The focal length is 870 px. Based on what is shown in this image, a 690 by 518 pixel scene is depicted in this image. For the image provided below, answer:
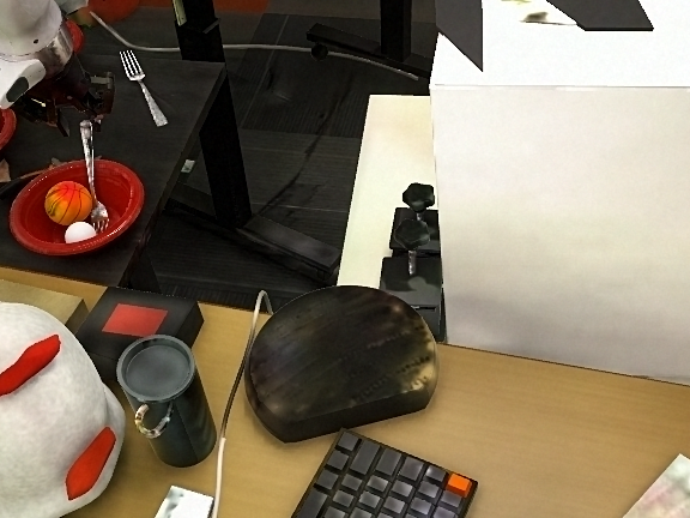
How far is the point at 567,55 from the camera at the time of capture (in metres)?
0.831

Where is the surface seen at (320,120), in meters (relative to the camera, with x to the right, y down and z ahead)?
(-0.070, -0.394, 2.463)

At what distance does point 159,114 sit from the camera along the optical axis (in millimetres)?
1343

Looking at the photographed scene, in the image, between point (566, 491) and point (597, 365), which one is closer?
point (566, 491)

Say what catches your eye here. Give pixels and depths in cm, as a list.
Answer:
- utensil [88,144]: 120.1 cm
- white plush toy [10,439]: 77.0 cm
- dark cylindrical canister [180,410]: 83.0 cm

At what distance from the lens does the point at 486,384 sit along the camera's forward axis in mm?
943

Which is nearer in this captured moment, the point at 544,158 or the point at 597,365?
the point at 544,158

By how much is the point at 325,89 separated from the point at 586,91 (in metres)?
1.815

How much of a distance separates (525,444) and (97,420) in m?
0.429

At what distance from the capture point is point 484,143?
853 mm

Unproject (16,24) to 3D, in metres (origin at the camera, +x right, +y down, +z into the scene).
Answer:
(-0.345, -0.246, 0.908)

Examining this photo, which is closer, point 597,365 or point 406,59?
point 597,365

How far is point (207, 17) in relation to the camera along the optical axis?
5.480 feet

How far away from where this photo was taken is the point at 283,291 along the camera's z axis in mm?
2042

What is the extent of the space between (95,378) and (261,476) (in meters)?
0.196

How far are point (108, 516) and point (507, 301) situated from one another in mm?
496

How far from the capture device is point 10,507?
2.672 ft

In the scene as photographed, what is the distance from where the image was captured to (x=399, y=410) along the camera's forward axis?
91.5 centimetres
